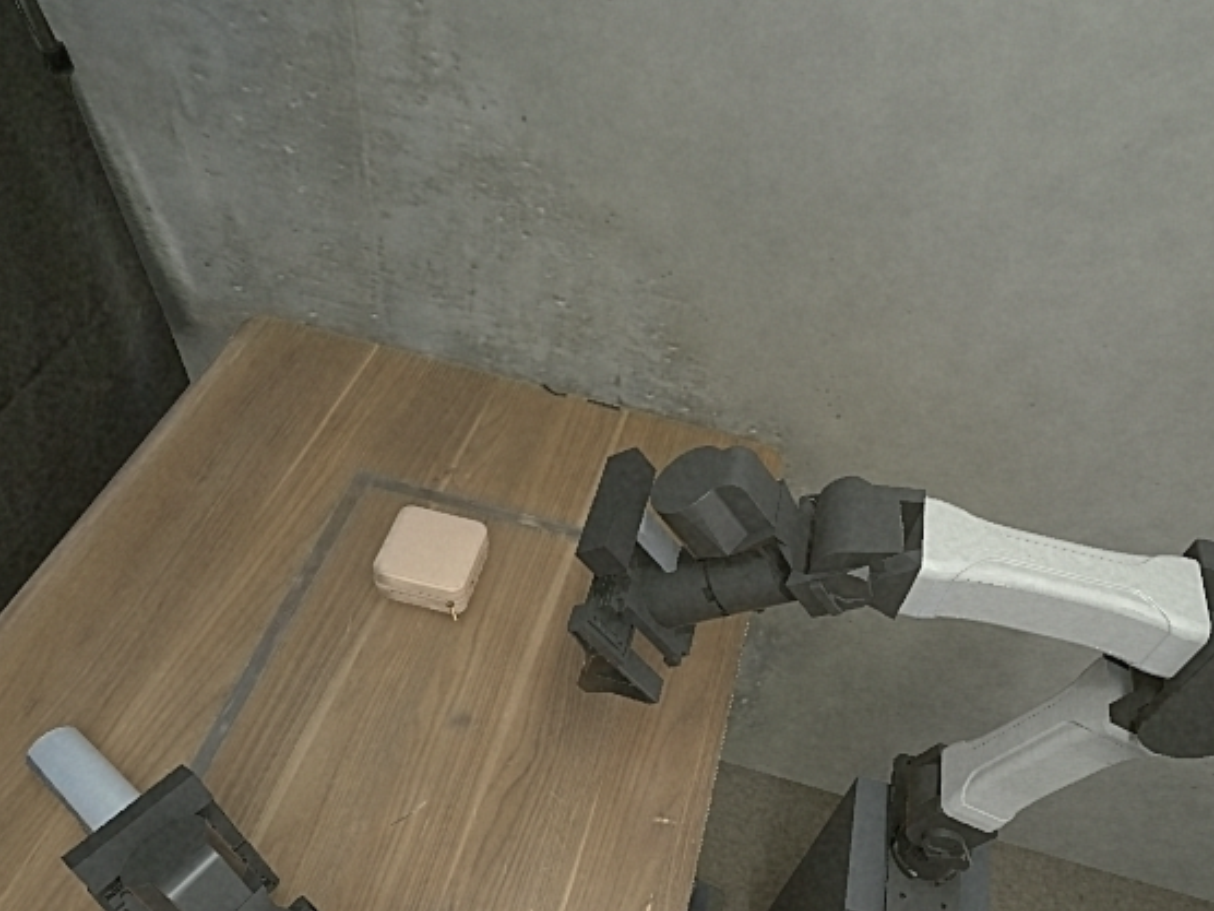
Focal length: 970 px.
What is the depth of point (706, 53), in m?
0.92
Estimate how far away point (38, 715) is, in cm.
91.2
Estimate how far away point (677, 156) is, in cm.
100.6
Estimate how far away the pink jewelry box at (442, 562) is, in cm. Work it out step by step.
Physical size ≈ 10.5 cm
Opposite edges: (383, 543), (478, 574)
Size in pixels = √((478 - 383)² + (574 - 543)²) = 100 px
Distance from the camera = focal length · physical size / size in pixels = 970 · 10.5 / 100 = 101.8 cm
